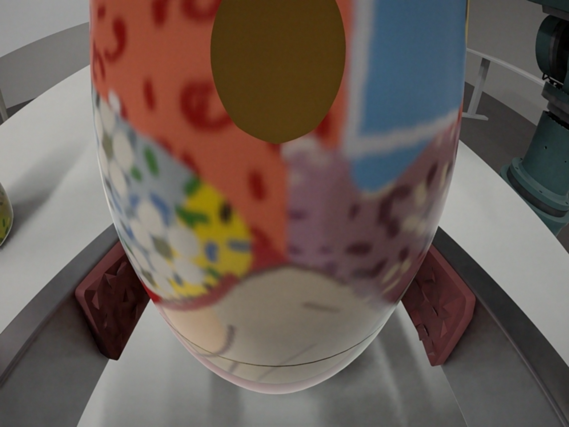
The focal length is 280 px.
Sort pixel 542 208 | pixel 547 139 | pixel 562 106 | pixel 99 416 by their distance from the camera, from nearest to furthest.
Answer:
1. pixel 99 416
2. pixel 562 106
3. pixel 547 139
4. pixel 542 208

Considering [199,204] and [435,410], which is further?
[435,410]

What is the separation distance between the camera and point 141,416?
76 millimetres

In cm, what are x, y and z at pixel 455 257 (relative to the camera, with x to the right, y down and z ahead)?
(3.1, 0.8, 4.5)

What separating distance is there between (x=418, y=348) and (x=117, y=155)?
12.3cm

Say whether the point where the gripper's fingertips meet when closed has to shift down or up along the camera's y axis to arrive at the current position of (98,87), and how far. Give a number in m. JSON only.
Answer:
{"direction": "up", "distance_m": 0.016}

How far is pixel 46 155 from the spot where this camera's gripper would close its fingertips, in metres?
0.293

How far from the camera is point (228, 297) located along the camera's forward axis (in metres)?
0.026

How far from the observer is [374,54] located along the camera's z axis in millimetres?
15

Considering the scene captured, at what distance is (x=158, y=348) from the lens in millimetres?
98

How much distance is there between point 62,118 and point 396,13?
44.1cm

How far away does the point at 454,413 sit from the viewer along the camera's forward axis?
7.7cm

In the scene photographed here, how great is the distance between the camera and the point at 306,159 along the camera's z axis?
0.059 ft

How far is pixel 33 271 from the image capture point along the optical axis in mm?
117

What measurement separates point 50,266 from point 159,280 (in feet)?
0.502

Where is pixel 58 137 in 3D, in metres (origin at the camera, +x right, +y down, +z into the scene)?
(-0.263, -0.089, 0.249)

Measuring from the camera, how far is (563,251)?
139 millimetres

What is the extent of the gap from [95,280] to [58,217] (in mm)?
169

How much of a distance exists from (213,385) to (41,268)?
122 mm

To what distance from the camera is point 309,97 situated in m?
0.020

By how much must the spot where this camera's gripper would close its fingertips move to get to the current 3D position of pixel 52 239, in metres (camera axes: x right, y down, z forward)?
(-0.144, 0.012, 0.063)

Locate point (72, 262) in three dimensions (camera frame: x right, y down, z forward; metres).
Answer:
(-0.038, 0.009, 0.040)

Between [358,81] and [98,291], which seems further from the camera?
[98,291]

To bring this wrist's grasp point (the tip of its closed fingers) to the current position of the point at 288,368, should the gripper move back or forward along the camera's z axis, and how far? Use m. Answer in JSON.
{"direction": "back", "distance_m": 0.036}

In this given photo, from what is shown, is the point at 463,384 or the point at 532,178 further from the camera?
the point at 532,178

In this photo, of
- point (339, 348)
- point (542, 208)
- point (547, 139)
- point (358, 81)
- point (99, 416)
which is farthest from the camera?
point (542, 208)
